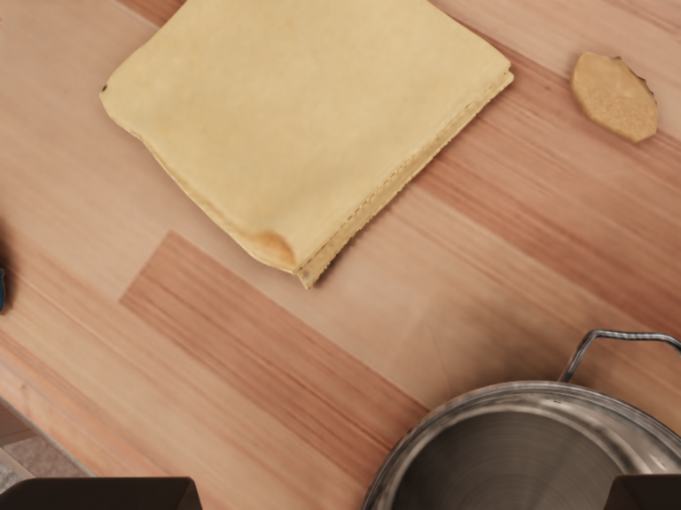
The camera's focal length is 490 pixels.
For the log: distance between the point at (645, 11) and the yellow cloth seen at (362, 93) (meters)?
Straight line: 0.104 m.
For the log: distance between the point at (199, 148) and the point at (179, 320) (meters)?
Straight line: 0.059 m.
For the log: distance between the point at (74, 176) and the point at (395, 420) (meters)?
Straight line: 0.142 m.
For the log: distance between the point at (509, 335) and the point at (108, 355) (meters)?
Straight line: 0.133 m.
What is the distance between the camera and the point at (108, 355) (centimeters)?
It's about 16.7 cm away.
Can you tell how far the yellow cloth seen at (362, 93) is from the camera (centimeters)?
I'd say 16.7 cm.
